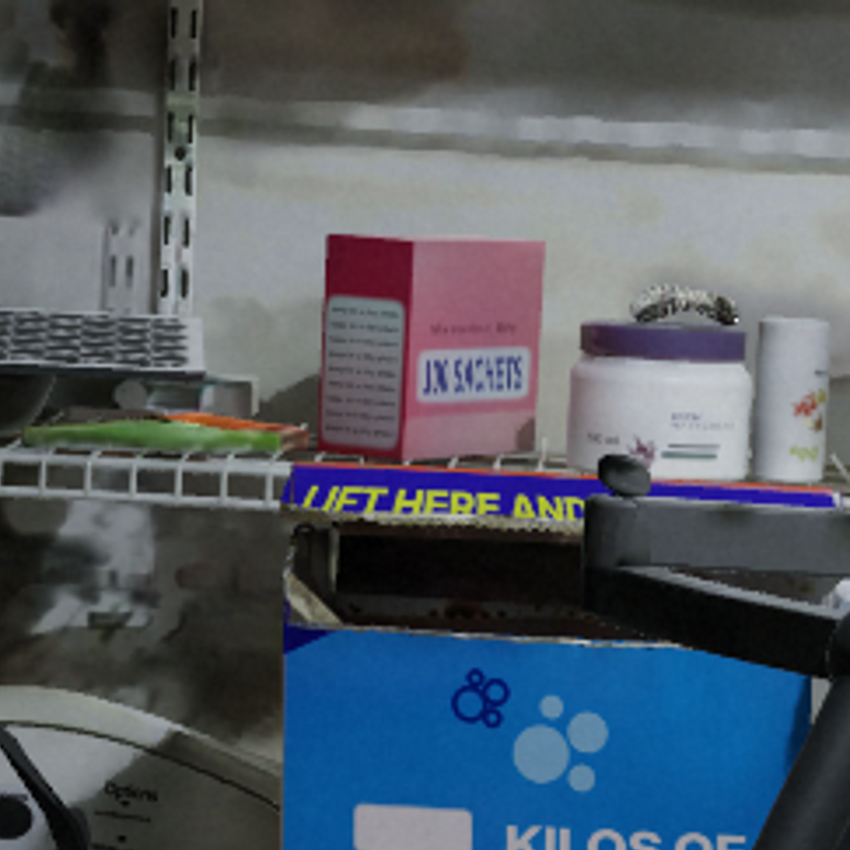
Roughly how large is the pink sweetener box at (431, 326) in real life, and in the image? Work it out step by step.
Actual size ~ 12.9 cm
Edges: (425, 458), (436, 234)
Size in pixels = sqrt((436 - 425)**2 + (458 - 234)**2) = 224 px
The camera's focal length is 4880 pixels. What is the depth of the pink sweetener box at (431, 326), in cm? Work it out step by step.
Depth = focal length * actual size / size in pixels = 4880 * 12.9 / 224 = 281.0 cm
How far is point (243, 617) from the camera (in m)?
3.074
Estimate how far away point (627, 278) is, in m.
3.064
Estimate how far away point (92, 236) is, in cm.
304.1
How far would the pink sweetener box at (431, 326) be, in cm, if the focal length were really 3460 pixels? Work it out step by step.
Depth = focal length * actual size / size in pixels = 3460 * 12.9 / 224 = 199.3 cm
